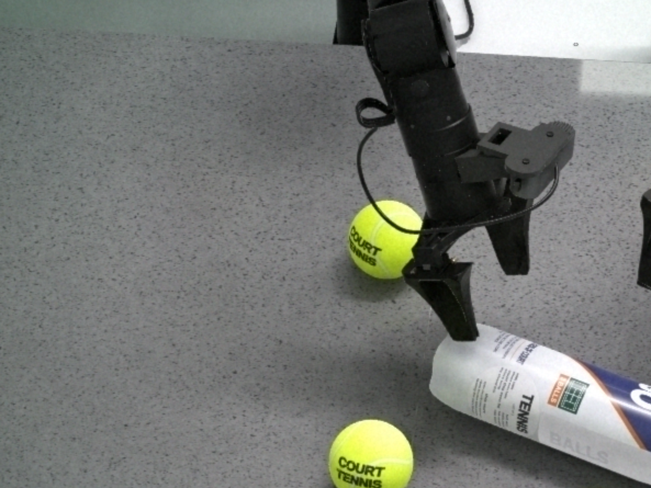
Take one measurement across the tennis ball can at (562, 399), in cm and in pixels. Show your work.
True size ≈ 7.3 cm
Edges: (545, 445), (579, 359)
Apparent size = sqrt((579 - 545)^2 + (445 - 359)^2) = 92 px
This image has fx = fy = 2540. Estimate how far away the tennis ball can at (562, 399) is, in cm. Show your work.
Depth = focal length * true size / apparent size = 2540 * 7.3 / 92 = 201.5 cm
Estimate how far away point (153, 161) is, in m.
2.292
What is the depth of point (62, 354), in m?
2.148
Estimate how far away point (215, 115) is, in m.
2.328
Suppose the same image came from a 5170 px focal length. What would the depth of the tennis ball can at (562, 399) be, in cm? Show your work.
Depth = focal length * true size / apparent size = 5170 * 7.3 / 92 = 410.2 cm
